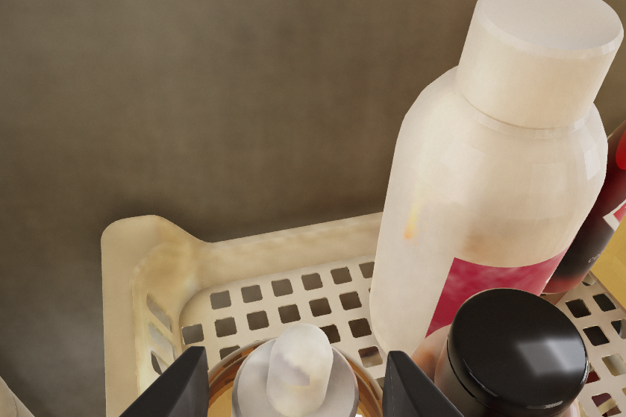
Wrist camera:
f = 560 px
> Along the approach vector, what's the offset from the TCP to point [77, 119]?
11.3 cm
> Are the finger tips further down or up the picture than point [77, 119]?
down
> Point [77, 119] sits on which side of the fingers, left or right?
left
